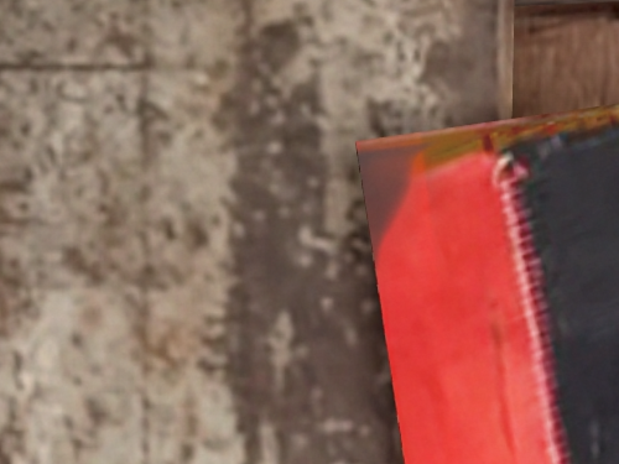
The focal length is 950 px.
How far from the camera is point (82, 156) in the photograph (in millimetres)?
191

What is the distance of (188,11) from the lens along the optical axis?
19.0 centimetres

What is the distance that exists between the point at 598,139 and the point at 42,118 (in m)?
0.108

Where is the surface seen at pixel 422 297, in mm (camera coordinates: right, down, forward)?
(22, 13, 178)

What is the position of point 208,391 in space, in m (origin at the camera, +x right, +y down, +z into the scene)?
(-0.020, 0.032, 0.187)

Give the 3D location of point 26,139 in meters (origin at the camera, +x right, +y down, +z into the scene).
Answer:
(-0.055, -0.018, 0.192)

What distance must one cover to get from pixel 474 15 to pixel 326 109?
1.35 inches

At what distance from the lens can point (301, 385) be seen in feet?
0.609

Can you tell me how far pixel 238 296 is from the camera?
0.187 meters

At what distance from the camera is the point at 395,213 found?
178 millimetres

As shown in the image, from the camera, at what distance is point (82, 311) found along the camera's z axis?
190 mm

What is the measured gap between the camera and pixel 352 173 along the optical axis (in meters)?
0.187

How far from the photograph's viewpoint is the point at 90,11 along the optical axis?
192 millimetres

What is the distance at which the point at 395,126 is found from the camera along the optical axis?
0.611 ft
